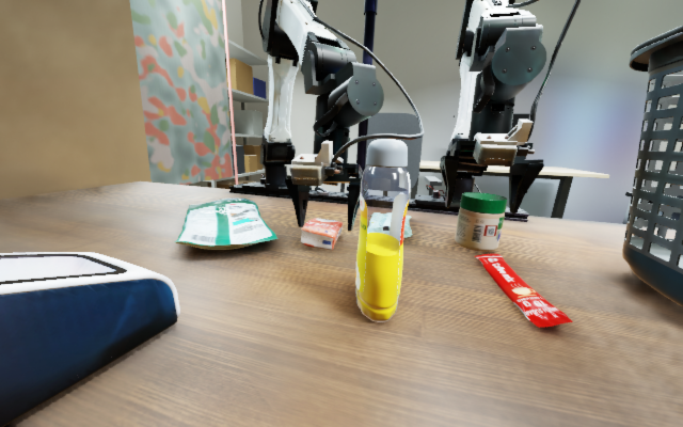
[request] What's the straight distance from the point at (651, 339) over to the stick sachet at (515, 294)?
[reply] 103 millimetres
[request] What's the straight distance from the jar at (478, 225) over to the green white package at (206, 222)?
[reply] 460 millimetres
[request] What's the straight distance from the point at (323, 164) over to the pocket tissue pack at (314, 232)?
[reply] 109 millimetres
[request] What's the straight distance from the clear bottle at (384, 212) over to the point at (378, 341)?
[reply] 108 millimetres
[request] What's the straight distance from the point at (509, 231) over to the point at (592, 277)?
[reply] 184 millimetres
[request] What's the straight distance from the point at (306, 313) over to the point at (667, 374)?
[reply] 285 millimetres
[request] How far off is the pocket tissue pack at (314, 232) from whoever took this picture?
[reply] Maybe 393 millimetres.
